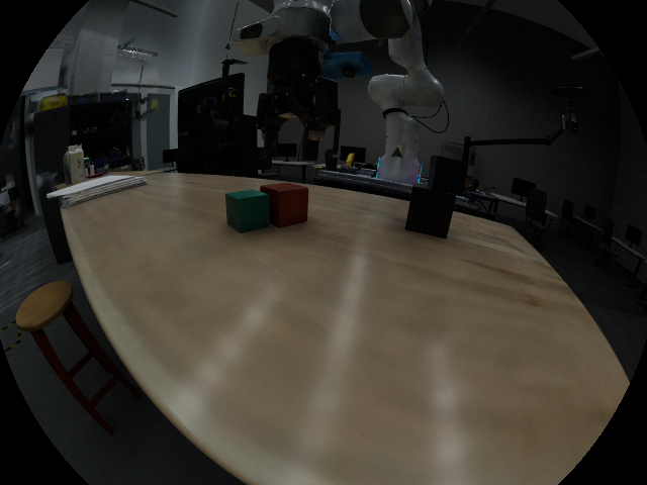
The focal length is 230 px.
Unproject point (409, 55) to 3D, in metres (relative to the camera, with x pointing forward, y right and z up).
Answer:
(0.505, 0.260, 0.563)

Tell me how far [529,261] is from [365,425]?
0.352 m

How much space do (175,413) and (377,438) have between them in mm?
92

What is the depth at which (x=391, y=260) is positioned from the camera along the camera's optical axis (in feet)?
0.784

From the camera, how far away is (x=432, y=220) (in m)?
0.314

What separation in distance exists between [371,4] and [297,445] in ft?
1.433

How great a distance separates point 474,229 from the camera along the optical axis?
0.378 metres

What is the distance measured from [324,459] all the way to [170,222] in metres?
0.350

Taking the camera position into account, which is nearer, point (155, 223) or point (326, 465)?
point (326, 465)

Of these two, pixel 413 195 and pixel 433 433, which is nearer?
pixel 433 433

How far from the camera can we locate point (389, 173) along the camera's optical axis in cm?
70.2

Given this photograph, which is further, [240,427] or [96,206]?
[96,206]

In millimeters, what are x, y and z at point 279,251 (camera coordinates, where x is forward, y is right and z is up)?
(241, -46, -9)

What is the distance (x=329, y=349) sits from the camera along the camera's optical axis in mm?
125

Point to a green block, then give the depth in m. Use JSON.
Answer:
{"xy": [244, 210], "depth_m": 0.271}

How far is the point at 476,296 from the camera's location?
0.178 metres

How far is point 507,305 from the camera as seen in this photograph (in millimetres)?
163

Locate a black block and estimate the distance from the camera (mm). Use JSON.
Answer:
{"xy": [438, 211], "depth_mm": 306}

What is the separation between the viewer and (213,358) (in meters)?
0.108
